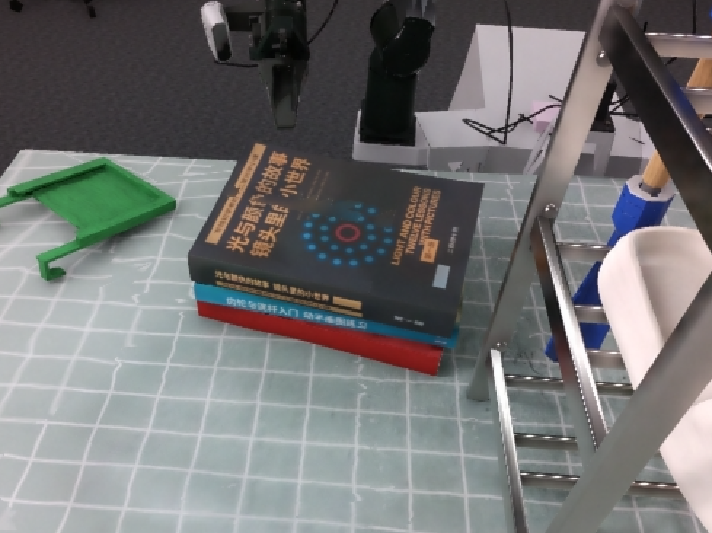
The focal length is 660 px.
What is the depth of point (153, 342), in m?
0.671
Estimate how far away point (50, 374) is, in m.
0.642
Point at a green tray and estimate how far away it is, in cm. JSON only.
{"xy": [93, 190], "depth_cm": 83.3}
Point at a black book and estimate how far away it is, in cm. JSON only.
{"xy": [315, 257], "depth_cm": 62.5}
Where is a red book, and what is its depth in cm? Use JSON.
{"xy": [296, 328], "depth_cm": 66.1}
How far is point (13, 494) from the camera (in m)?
0.553
